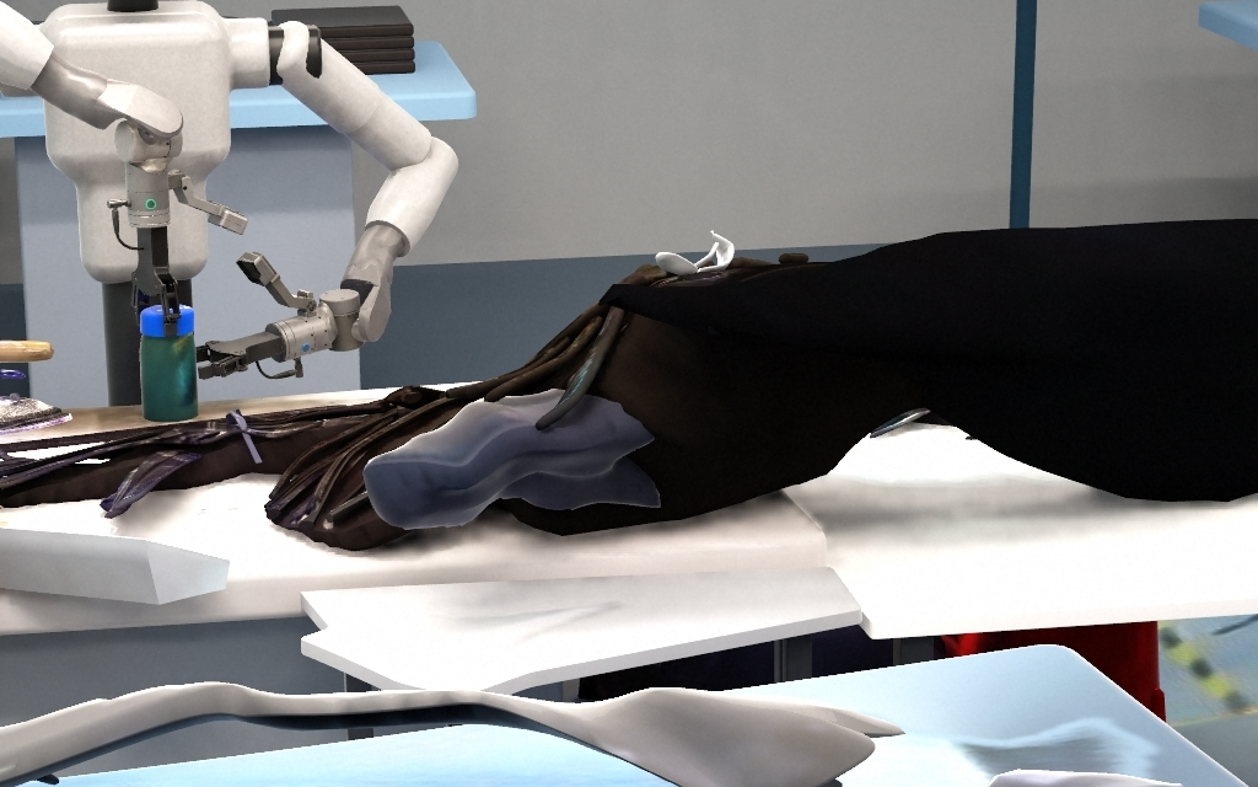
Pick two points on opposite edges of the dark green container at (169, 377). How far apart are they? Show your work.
True span: about 7.7 cm
Edges: (140, 379), (196, 376)
Span in pixels = sqrt((196 - 140)^2 + (379 - 376)^2) = 56 px
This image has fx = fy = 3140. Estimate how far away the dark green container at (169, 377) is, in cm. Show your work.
Depth = focal length * true span / span in pixels = 3140 * 7.7 / 56 = 431.8 cm
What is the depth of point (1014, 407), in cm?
384.7
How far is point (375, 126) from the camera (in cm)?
458.3
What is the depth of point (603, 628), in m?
3.554
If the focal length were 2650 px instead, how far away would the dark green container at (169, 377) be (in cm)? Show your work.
Depth = focal length * true span / span in pixels = 2650 * 7.7 / 56 = 364.4 cm
